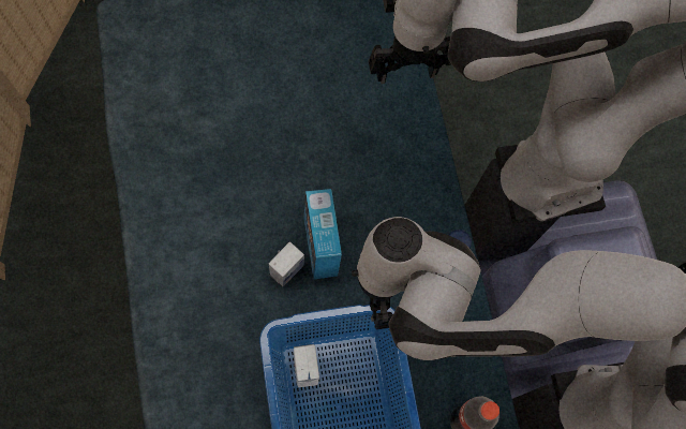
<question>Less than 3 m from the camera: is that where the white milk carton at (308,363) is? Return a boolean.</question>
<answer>true</answer>
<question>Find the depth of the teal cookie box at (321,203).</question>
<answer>~1.54 m</answer>
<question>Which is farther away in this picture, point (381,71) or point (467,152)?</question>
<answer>point (467,152)</answer>
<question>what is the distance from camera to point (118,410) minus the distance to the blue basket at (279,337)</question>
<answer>~0.68 m</answer>
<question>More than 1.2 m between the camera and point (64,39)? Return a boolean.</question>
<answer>true</answer>
